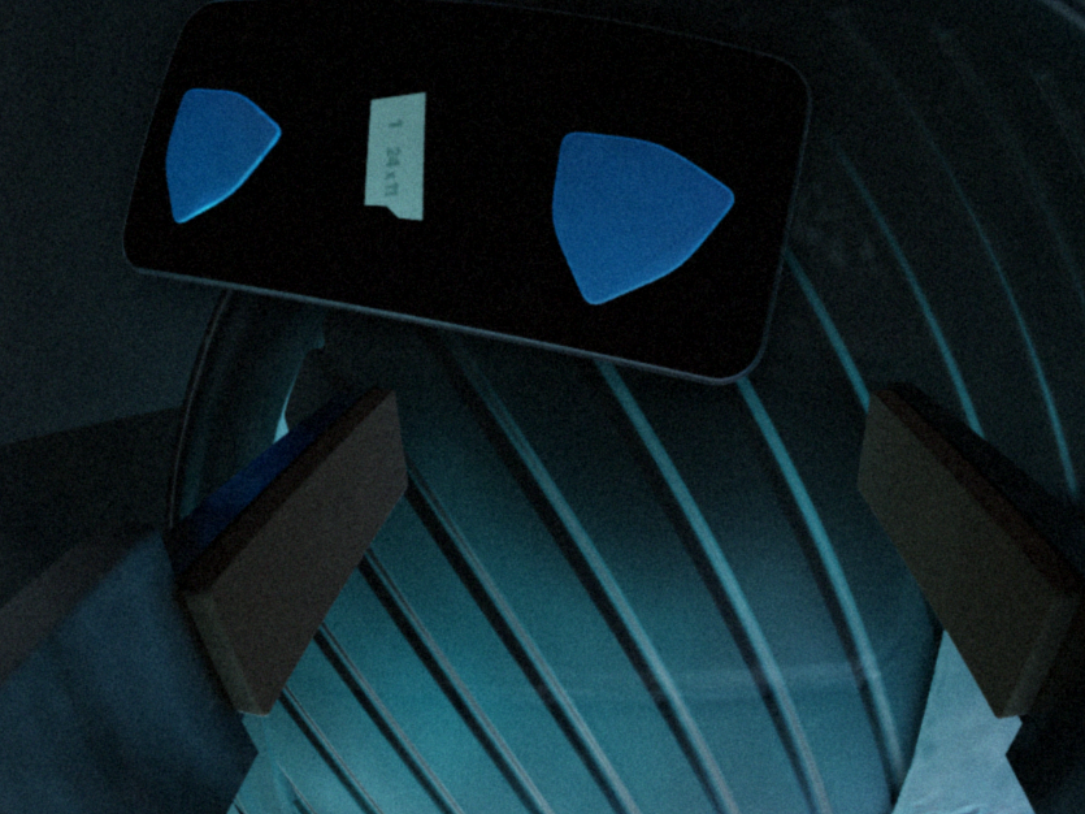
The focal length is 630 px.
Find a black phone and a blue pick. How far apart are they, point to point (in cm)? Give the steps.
Black phone: at (612, 77), depth ≈ 10.4 cm
Blue pick: at (611, 232), depth ≈ 10.6 cm
Offset across the image ≈ 3.0 cm
Depth offset = 10.6 − 10.4 = 0.2 cm
Distance = √(offset across the image² + depth offset²) = √(3.0² + 0.2²) = 3.0 cm
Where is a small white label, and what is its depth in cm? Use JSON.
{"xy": [390, 146], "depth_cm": 10.4}
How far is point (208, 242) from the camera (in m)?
0.106
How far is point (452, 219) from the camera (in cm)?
10.7
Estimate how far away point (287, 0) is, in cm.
10.0
